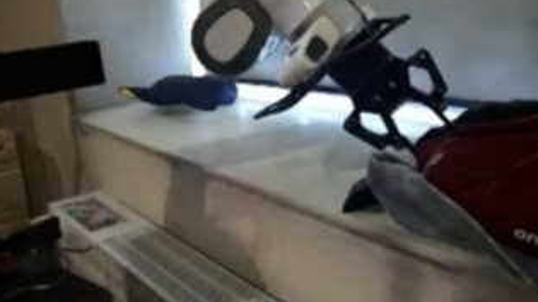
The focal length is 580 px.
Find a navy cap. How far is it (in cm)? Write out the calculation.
Pixel: (205, 87)
Endpoints: (119, 87), (237, 96)
Size in pixels = √((237 − 119)² + (96 − 87)²) = 118 px
Physical size ≈ 27.0 cm
Distance = focal length × physical size / size in pixels = 580 × 27.0 / 118 = 132.7 cm
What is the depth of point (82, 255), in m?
1.14
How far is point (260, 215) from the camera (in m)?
0.83
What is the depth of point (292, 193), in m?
0.74
